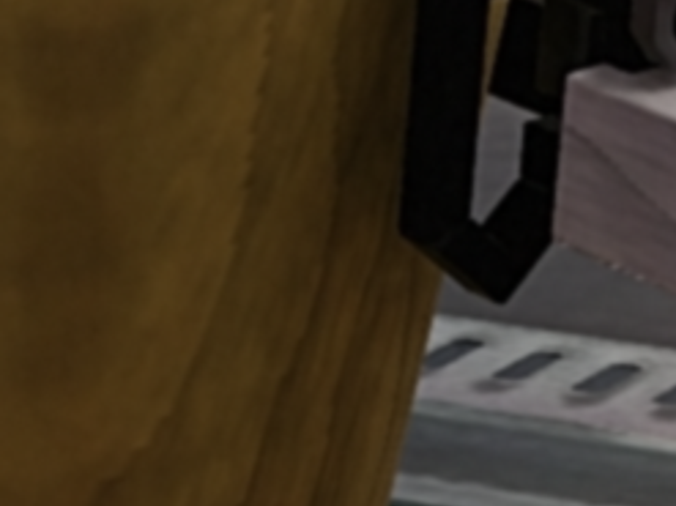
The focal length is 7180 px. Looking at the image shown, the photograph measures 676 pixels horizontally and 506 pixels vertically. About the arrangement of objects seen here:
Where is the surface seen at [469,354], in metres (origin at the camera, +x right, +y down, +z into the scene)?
(0.015, 0.012, 0.832)

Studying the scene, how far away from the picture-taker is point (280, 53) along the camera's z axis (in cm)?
47.6

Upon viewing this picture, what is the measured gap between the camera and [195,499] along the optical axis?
0.489 meters

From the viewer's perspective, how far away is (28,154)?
0.478 metres

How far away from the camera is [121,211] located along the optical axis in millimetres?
479

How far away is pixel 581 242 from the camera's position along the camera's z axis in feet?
1.538

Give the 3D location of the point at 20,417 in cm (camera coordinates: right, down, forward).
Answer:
(-2.1, 1.1, 48.5)

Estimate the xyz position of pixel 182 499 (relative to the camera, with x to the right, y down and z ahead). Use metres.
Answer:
(-0.011, 0.017, 0.488)

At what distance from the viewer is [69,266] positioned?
0.480m

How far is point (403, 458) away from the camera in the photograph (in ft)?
2.586

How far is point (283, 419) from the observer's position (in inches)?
19.26

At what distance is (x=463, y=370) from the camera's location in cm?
82.5
